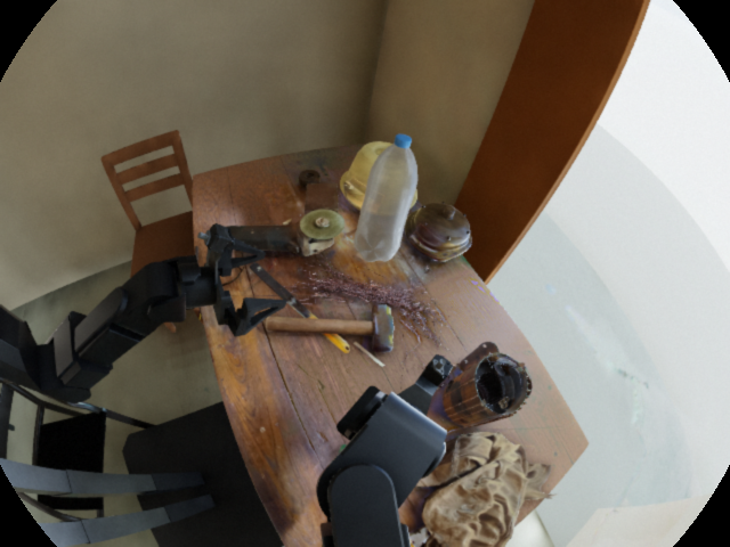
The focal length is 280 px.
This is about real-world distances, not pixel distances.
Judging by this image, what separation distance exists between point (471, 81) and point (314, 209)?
0.740 meters

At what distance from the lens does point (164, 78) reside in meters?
0.834

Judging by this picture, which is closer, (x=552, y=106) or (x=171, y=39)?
(x=552, y=106)

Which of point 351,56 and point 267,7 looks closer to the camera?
point 267,7

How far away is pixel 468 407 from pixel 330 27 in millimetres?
1558

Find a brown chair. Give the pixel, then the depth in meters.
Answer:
(152,237), 1.016 meters

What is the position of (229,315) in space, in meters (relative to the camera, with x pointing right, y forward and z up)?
(-0.192, 0.370, -0.059)

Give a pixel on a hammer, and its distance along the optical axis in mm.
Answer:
[381,312], 591 mm

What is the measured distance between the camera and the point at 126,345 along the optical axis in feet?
1.004

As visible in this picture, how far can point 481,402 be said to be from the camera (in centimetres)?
39.6

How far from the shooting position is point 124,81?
2.383ft

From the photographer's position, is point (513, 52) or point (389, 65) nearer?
point (513, 52)

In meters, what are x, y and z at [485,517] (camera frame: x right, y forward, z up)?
(0.215, 0.342, -0.438)

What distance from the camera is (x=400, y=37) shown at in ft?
3.319

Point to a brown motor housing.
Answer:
(505,376)

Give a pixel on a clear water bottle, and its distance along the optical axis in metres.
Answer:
(388, 198), 0.543 metres

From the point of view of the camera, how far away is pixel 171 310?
0.304m

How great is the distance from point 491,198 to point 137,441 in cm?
164.0

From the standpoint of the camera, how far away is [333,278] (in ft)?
2.163

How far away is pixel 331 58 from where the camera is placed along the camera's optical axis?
3.742ft

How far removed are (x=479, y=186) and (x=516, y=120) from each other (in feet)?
0.927
